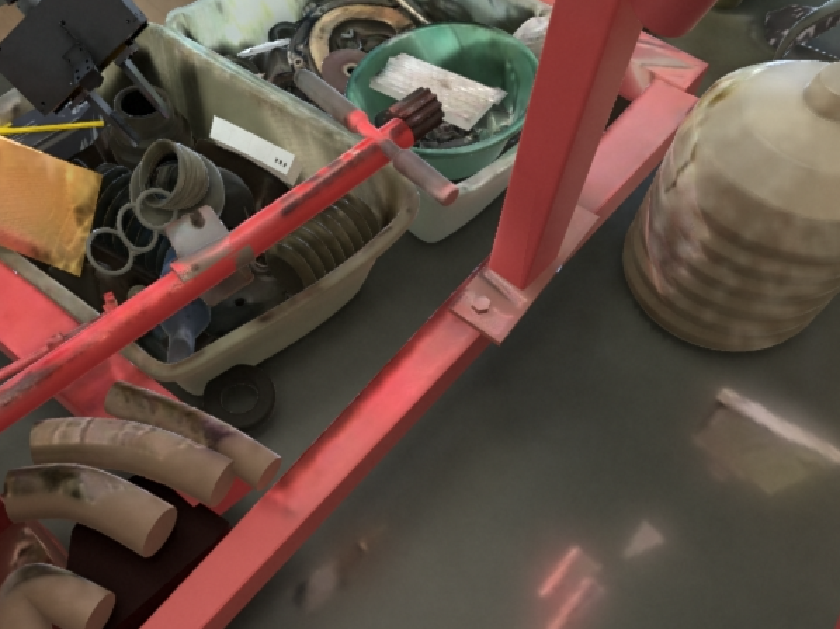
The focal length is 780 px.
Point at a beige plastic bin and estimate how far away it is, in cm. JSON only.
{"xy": [267, 327], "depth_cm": 86.2}
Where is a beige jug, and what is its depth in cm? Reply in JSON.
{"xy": [715, 266], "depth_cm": 88.7}
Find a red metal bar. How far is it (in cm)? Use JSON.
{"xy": [190, 275], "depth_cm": 78.8}
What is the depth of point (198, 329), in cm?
93.6
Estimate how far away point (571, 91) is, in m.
0.63
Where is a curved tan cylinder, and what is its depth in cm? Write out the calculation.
Location: (200, 438)
Opposite edges: (123, 544), (162, 394)
Size in the image = sqrt((162 - 123)^2 + (544 - 394)^2) = 155 px
True size: about 14.5 cm
Depth = focal length * true size / size in the image = 780 * 14.5 / 155 = 73.0 cm
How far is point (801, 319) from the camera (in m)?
0.95
